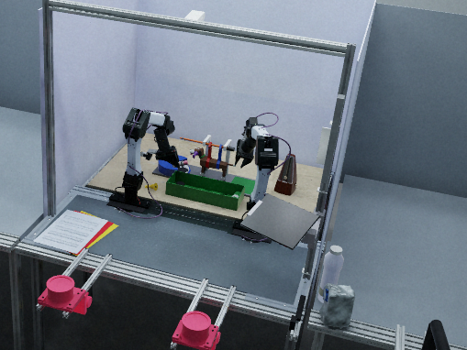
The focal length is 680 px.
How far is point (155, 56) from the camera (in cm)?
374.7
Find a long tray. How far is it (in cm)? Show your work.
Location: (205, 193)
Endpoints: (166, 181), (243, 199)
Apparent size = sqrt((243 - 166)^2 + (199 - 181)^2) = 79 px
Real size ≈ 38.5 cm
Depth = focal length * real size / apparent size = 680 * 38.5 / 79 = 331.4 cm
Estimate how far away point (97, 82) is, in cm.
336.3
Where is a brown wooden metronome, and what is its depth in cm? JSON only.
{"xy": [281, 188], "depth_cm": 341.1}
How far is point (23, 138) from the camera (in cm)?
378.9
